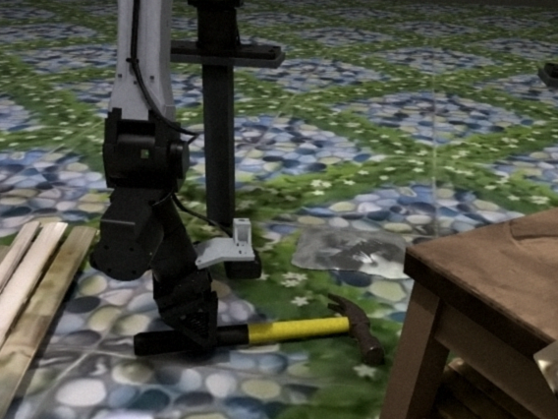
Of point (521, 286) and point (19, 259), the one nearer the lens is point (521, 286).
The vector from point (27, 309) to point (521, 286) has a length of 65.6 centimetres.
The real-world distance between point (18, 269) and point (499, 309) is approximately 74.8 centimetres.
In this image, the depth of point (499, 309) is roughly 45.8 centimetres.
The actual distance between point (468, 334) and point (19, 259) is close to 72.9 centimetres.
